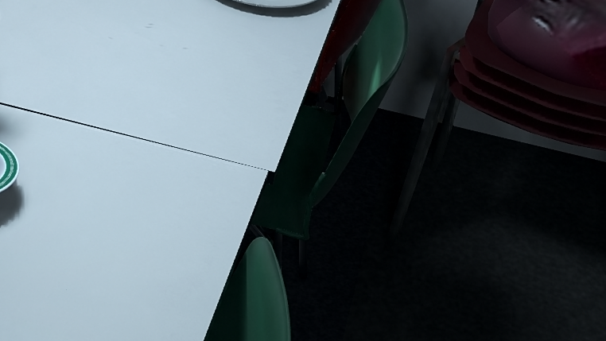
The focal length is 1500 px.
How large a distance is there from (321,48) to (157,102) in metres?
0.378

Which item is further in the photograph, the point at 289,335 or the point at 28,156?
the point at 28,156

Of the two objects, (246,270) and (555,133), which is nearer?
(246,270)

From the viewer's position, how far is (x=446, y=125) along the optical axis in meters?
3.667

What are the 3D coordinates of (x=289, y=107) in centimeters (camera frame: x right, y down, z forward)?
(-2.3, -10.4, 247.7)

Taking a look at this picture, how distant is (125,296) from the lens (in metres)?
2.002

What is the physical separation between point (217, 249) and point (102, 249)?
16.4 centimetres

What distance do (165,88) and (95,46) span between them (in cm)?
16.4

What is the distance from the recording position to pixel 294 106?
2482mm

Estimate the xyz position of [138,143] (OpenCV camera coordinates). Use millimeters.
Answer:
(-254, -42, 2310)

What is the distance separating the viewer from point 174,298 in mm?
2016

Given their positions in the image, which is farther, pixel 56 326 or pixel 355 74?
pixel 355 74

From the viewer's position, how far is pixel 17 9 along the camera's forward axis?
8.490ft

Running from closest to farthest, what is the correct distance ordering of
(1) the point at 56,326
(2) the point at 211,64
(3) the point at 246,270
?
(1) the point at 56,326 → (3) the point at 246,270 → (2) the point at 211,64

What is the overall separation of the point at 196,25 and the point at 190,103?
0.862 ft

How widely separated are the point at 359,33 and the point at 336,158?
2.132 feet

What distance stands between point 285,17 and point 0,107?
62.6 cm

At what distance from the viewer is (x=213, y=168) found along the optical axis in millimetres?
2288

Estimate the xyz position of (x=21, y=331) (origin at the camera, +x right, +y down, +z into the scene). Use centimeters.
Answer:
(-36.0, 20.6, 190.8)

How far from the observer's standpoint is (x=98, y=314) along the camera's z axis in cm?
196.2

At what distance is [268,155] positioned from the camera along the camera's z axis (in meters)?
2.348

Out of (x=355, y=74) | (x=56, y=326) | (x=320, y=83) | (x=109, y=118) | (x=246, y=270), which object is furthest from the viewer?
(x=320, y=83)

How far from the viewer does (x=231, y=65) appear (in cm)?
255.8
